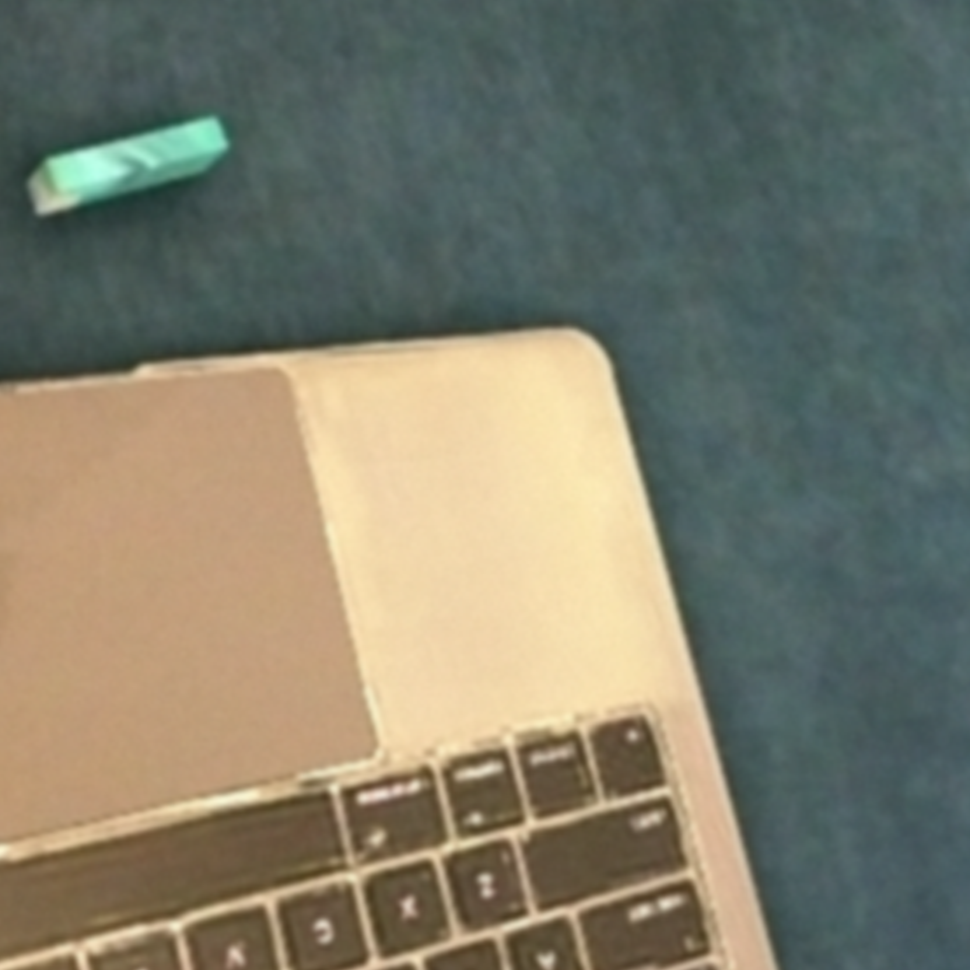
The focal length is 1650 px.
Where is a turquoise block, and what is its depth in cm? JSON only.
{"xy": [103, 180], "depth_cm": 34.7}
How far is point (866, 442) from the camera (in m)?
0.45
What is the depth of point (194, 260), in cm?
36.9
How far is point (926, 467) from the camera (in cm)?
45.3
